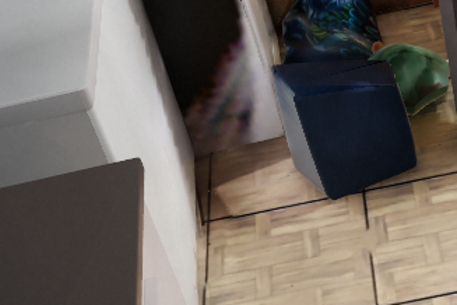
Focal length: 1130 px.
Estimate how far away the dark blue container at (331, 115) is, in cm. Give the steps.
Physical span: about 36.5 cm
Opposite edges: (331, 61), (362, 188)
Span in pixels = sqrt((362 - 331)^2 + (188 - 61)^2) = 131 px
Depth = focal length * physical span / span in pixels = 1130 * 36.5 / 131 = 314.8 cm
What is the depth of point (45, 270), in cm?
179.9
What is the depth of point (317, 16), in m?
3.583
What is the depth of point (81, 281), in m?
1.764
